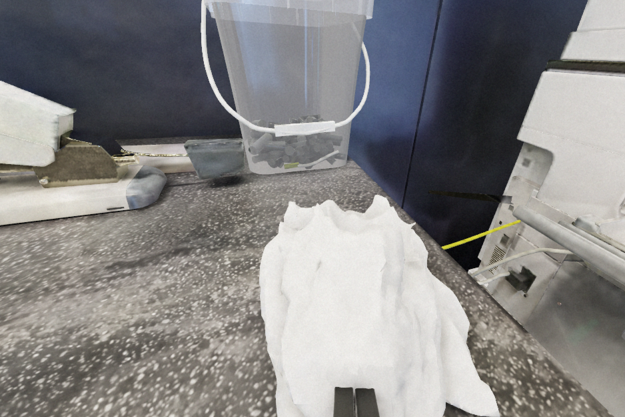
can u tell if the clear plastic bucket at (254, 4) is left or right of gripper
Left
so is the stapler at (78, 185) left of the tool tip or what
Yes
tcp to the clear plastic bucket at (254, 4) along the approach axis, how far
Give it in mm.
122 millimeters
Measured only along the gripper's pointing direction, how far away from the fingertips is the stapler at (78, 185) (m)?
0.163 meters
